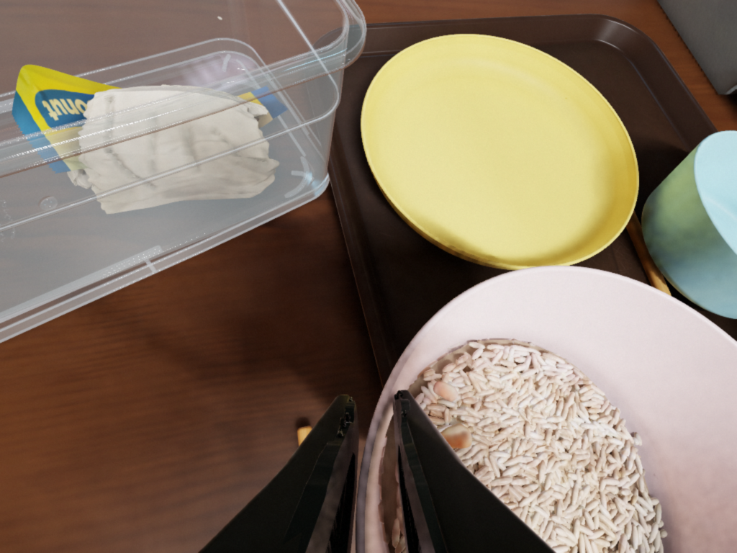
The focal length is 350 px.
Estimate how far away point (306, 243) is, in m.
0.215
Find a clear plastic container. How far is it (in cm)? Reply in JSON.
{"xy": [42, 311], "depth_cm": 17.2}
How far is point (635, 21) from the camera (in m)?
0.339
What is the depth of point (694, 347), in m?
0.103
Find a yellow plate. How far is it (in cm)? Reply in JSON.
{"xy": [543, 172], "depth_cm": 24.8}
